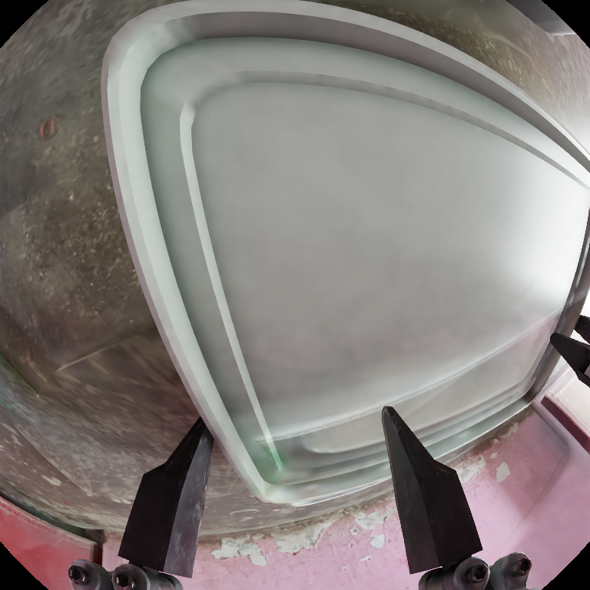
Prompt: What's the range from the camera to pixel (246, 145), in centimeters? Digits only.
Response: 5.2

